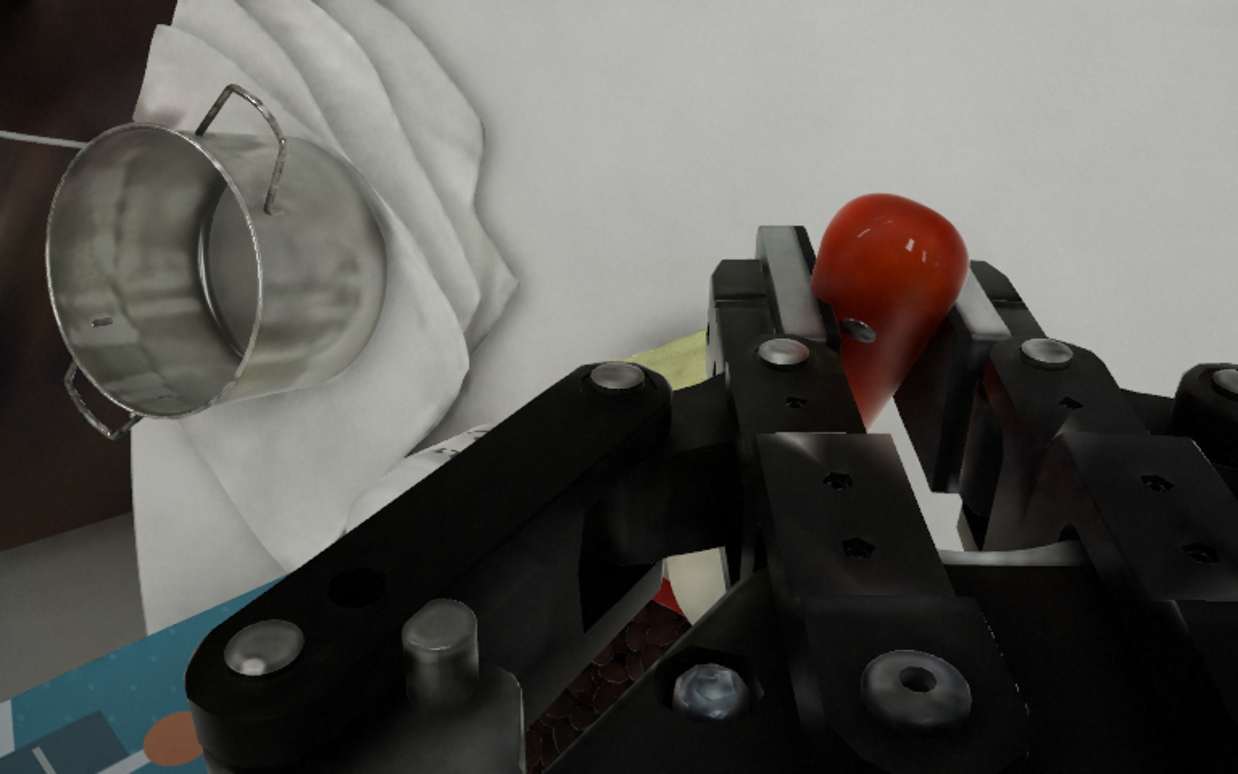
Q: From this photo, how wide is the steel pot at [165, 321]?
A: approx. 109 mm
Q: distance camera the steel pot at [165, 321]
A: approx. 430 mm
